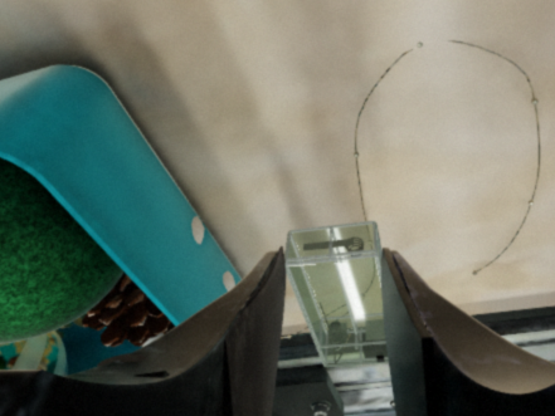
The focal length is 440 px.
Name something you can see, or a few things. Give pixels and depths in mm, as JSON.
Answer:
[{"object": "blue basket", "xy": [1, 116], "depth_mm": 130}]

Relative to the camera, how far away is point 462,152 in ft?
0.57

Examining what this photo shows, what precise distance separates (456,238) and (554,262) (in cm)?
5.8

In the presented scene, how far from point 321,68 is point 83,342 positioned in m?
0.24

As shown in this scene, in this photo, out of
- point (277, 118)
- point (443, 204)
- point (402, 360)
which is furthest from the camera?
point (443, 204)

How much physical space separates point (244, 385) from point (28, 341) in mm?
196

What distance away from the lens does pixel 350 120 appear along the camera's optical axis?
0.17 meters

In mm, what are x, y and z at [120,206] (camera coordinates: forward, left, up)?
(155, 51, 1)

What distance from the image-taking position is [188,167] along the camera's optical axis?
195mm

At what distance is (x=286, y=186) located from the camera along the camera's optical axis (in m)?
0.20

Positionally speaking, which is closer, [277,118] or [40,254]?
[40,254]

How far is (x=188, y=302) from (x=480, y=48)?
0.14m

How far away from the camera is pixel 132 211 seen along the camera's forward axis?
6.33 inches

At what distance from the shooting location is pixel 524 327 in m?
0.27

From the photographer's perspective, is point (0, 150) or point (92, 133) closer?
point (0, 150)

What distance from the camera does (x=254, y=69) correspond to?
0.517 ft

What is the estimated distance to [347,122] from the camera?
170mm

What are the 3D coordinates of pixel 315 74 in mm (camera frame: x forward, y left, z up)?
(156, -14, 49)
